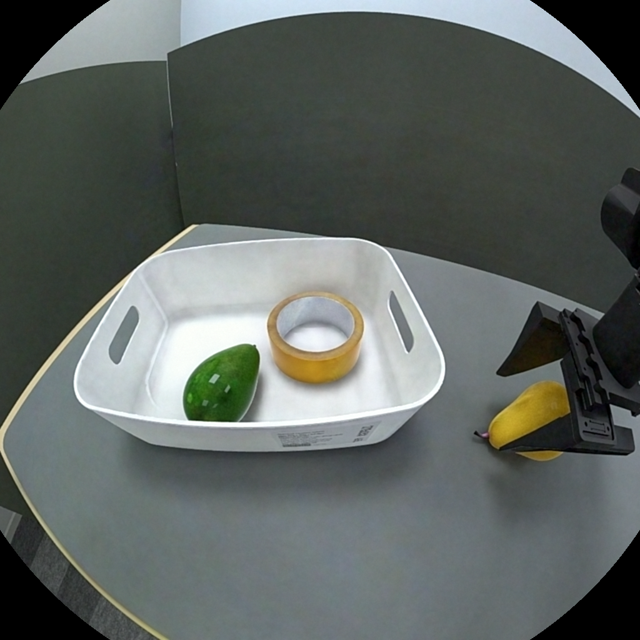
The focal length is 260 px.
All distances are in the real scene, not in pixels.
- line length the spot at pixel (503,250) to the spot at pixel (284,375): 24.9 inches
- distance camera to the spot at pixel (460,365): 10.6 inches
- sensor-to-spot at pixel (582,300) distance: 20.5 inches
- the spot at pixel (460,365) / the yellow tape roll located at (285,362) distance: 7.7 inches
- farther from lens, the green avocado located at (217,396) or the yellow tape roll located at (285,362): The yellow tape roll
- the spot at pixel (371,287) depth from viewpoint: 11.7 inches
